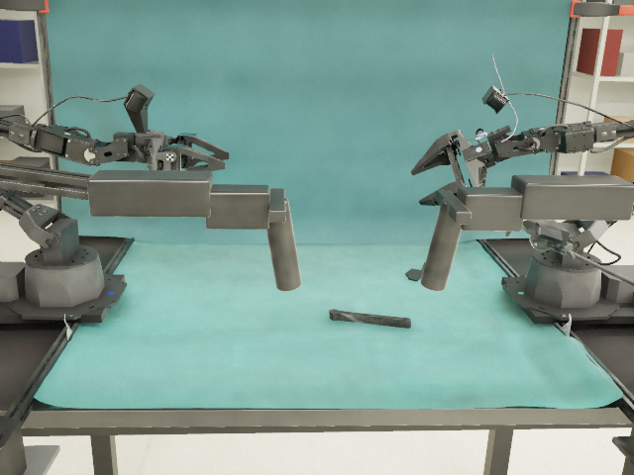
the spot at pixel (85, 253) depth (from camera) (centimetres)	118
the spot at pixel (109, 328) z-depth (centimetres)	113
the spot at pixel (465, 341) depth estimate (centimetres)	112
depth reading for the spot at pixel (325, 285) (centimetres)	134
